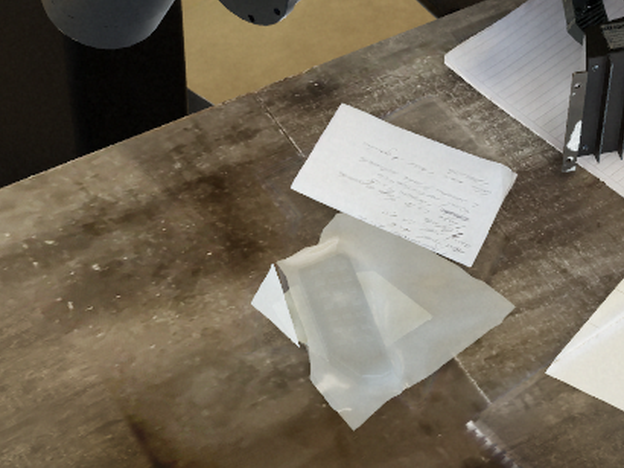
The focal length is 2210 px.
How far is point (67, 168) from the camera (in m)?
1.706
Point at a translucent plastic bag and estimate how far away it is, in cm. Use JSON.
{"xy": [388, 322], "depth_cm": 158.5}
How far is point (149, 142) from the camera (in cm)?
172.4
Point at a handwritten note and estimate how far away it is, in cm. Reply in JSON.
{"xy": [382, 156], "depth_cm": 169.4}
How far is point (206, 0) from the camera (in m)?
3.175
